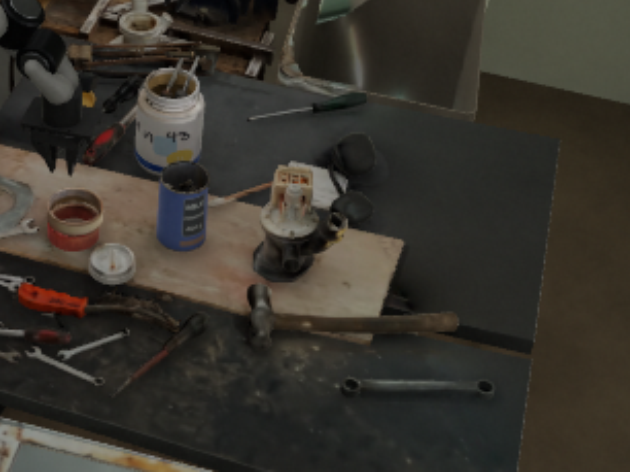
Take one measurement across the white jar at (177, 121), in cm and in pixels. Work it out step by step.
Actual size ~ 10.3 cm
Edges: (136, 121), (203, 121)
Size in the image = 203 - 136 = 67 px
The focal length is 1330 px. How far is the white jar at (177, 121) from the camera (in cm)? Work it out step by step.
Distance from the camera = focal length * actual size / size in the image = 1330 * 10.3 / 67 = 204.5 cm
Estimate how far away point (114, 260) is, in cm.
191.1
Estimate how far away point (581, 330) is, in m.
2.971
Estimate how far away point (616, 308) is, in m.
3.028
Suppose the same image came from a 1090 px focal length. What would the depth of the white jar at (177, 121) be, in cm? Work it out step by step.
Distance from the camera = focal length * actual size / size in the image = 1090 * 10.3 / 67 = 167.6 cm
